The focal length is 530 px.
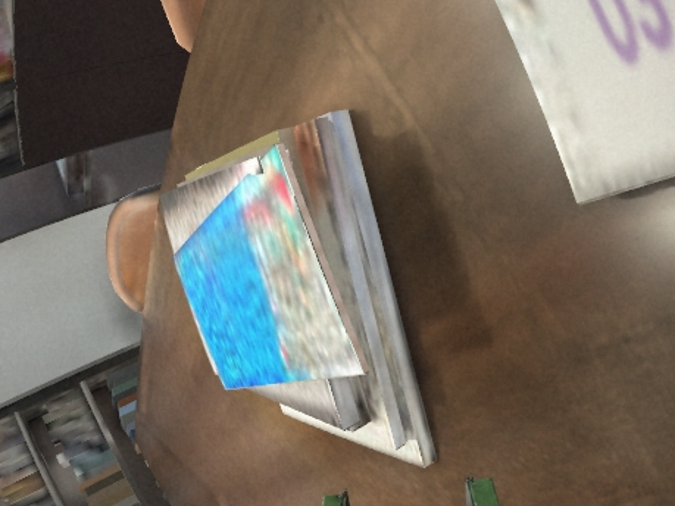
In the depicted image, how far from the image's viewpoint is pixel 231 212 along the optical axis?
396 millimetres

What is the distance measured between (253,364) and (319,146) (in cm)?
20.0

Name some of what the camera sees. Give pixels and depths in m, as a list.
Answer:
- book [340,259]: 0.387 m
- blue magazine [250,258]: 0.392 m

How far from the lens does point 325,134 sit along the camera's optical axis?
0.369m

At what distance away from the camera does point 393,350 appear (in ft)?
1.328

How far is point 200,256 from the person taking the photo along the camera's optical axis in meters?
0.475

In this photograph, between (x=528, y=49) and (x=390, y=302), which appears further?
(x=390, y=302)

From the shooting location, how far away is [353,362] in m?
0.323

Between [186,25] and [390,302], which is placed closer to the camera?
[390,302]

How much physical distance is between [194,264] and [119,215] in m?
0.478

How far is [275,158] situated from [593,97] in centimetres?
18.8

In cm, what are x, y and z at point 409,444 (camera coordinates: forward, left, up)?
(42.6, -5.9, -16.2)

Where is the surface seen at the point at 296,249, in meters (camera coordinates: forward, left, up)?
(0.335, 0.026, 0.002)

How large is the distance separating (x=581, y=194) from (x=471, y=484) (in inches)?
6.03

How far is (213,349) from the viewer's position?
527 mm

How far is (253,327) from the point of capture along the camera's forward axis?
42.7 cm

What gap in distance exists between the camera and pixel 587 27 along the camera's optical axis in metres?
0.202
